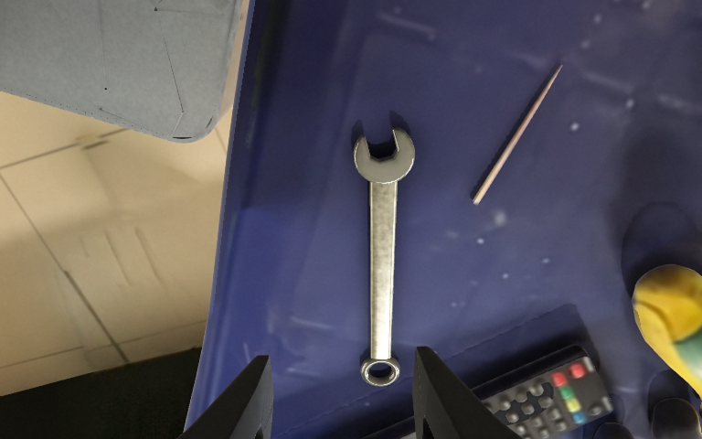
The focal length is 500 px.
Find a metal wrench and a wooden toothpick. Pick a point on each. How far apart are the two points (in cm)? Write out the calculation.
Metal wrench: pixel (385, 176), depth: about 18.4 cm
Wooden toothpick: pixel (511, 144), depth: about 18.1 cm
Gap across the image: about 4.7 cm
Depth gap = 18.4 - 18.1 = 0.3 cm
Total distance = sqrt(gap across the image^2 + depth gap^2) = sqrt(4.7^2 + 0.3^2) = 4.7 cm
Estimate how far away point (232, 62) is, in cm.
58.8
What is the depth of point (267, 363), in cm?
10.7
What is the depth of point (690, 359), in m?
0.20
